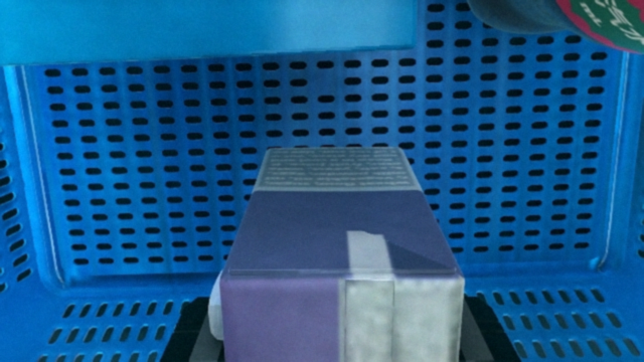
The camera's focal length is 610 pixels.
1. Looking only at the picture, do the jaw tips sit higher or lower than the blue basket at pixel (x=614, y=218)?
Lower
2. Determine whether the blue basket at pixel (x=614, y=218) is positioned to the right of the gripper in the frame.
Yes
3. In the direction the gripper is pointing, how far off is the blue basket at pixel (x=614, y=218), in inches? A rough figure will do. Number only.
6
